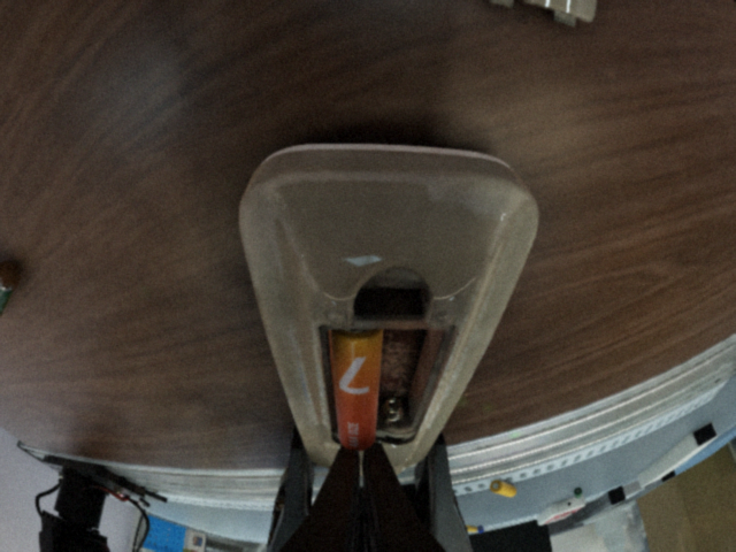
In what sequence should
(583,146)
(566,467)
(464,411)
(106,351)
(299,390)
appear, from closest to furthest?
(583,146) → (299,390) → (106,351) → (464,411) → (566,467)

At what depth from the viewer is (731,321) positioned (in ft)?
0.354

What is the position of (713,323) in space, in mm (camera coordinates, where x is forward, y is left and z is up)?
(106, -167, -23)

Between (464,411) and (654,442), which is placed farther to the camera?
(654,442)

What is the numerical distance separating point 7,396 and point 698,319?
0.454 metres

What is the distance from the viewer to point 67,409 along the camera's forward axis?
152 millimetres

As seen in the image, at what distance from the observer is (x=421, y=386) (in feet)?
0.261

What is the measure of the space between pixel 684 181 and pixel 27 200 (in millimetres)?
177

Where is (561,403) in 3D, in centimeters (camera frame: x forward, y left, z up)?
(13.6, -9.0, -5.9)

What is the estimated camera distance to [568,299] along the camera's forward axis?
0.089m

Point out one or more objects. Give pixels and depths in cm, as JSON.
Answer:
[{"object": "beige remote control", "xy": [362, 237], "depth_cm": 4.7}, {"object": "orange battery", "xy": [360, 363], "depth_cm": 6.5}]

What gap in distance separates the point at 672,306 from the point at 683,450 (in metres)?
0.372

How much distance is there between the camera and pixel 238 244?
0.243ft

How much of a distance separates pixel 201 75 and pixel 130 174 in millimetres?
28

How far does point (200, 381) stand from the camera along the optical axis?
0.114m

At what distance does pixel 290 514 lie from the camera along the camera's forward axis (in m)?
0.114

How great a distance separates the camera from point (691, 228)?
7.1 cm

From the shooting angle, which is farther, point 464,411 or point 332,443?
point 464,411
